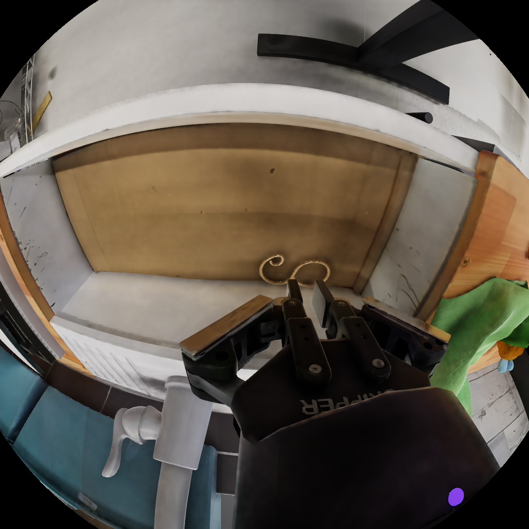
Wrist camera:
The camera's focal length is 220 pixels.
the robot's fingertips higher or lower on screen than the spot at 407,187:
lower
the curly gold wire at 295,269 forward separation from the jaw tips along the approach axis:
4 cm
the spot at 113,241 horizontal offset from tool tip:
left 19 cm
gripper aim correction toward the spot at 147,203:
left 13 cm, up 7 cm
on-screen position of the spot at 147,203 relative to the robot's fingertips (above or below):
above
